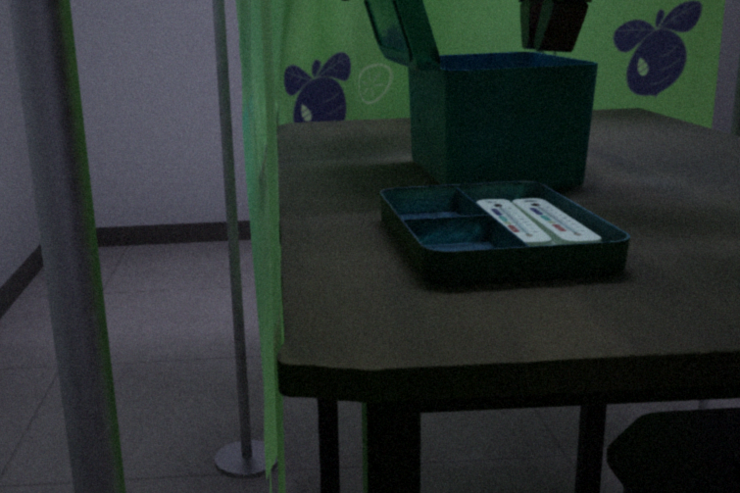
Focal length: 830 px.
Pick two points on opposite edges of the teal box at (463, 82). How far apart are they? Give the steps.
Real size: about 32.2 cm
Opposite edges: (365, 9), (585, 172)
Size in pixels = sqrt((585 - 365)^2 + (172 - 9)^2) = 274 px
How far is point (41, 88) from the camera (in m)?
0.305
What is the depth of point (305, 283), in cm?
62.7
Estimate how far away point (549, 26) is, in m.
0.782
